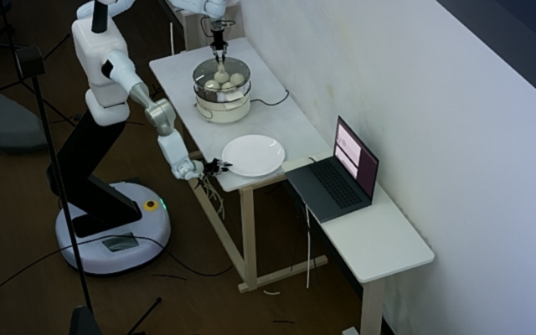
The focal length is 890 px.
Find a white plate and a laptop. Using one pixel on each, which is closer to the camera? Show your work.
White plate: pixel (249, 159), depth: about 443.2 cm
Laptop: pixel (324, 186), depth: about 401.5 cm
Depths: 401.5 < 443.2
Closer to the camera: laptop
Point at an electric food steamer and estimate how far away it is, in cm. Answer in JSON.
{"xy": [227, 104], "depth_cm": 455.1}
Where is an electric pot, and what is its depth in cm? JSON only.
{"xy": [209, 114], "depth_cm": 463.1}
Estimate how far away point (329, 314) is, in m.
4.665
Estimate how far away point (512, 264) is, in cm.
320.4
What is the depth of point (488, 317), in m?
3.487
